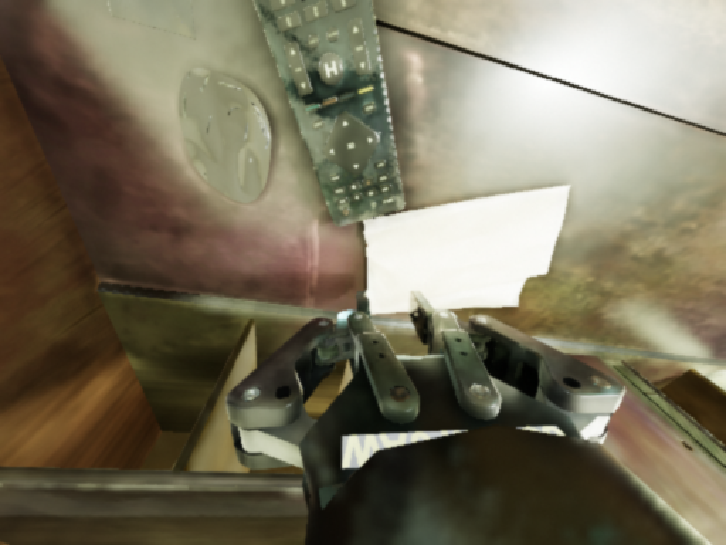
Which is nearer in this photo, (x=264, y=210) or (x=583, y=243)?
(x=264, y=210)

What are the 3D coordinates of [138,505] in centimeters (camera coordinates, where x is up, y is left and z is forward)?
(-14.5, 14.0, 14.6)

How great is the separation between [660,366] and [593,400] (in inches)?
16.82

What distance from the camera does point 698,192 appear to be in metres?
0.201

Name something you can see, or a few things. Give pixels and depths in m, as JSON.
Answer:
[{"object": "paper napkin", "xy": [516, 240], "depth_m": 0.211}]

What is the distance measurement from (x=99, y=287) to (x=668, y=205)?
51.2 centimetres

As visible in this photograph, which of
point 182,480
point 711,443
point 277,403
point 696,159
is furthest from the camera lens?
point 711,443

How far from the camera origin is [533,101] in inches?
6.30

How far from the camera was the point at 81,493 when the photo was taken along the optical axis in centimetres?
13.2

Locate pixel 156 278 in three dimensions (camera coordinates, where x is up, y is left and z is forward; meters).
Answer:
(-0.006, 0.191, 0.217)

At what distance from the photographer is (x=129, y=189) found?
17.6 centimetres

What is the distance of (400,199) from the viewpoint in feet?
0.556

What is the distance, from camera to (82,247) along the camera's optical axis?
19.6 centimetres

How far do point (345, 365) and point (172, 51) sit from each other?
0.300 m

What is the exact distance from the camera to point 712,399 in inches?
12.24

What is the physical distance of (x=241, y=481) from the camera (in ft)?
0.450

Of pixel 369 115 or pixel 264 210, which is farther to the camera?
pixel 264 210

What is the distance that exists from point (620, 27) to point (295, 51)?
19.7 centimetres
